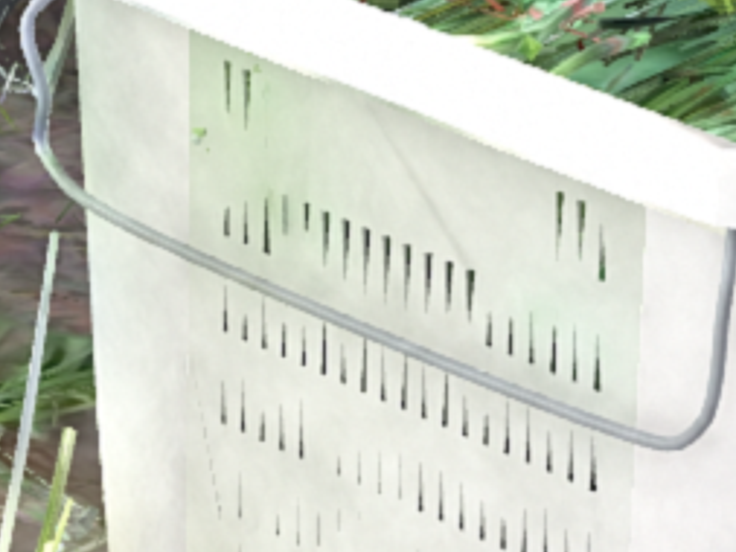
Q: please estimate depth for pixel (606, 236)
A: 6.9 ft.
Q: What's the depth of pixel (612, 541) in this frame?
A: 7.1 ft.
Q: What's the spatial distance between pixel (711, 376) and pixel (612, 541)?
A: 0.5 ft.
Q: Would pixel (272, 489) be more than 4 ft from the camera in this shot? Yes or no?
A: Yes.
